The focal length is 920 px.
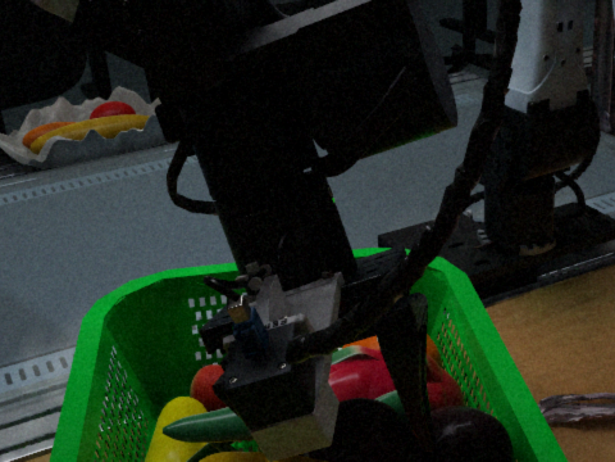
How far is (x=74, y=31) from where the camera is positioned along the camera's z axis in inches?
16.34

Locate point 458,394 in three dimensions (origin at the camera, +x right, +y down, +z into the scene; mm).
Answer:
(92, 100, 559)

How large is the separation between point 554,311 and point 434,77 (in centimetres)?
42.5

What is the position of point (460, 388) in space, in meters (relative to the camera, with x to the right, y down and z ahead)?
(0.099, 0.101, 0.592)

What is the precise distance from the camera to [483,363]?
1.811 ft

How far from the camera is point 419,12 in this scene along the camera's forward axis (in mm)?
425

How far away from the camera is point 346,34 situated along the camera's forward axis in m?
0.41

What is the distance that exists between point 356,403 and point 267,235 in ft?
0.33

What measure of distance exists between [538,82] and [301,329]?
0.42 metres

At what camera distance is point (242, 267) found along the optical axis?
0.45 meters

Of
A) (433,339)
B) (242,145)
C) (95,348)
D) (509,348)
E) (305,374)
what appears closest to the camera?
(305,374)

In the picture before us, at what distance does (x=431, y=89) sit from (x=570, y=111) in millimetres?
381

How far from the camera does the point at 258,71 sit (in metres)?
0.43

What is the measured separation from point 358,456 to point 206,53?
0.20 meters

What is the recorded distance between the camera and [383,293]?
1.038 feet

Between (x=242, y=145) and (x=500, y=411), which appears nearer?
(x=242, y=145)

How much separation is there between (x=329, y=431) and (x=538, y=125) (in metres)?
0.43

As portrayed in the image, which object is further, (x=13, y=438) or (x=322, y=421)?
(x=13, y=438)

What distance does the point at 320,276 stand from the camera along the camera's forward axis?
439mm

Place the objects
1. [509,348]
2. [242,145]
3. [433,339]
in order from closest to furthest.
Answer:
1. [242,145]
2. [433,339]
3. [509,348]

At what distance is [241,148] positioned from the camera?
0.43 metres

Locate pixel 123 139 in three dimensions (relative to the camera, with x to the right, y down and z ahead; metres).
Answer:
(-0.231, -0.115, 1.169)

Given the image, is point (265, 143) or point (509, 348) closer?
point (265, 143)
